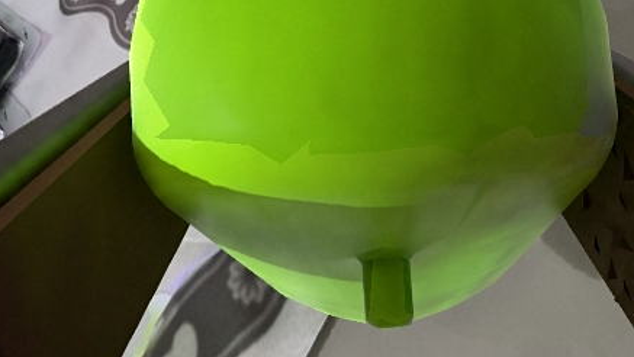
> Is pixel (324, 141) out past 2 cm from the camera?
Yep.
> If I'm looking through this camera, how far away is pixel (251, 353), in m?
Depth: 0.20 m.
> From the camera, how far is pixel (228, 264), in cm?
It's roughly 22 cm from the lens.
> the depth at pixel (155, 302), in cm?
I'd estimate 24 cm.
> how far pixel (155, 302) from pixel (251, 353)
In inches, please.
Approximately 2 in.
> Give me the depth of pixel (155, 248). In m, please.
Its depth is about 0.07 m.
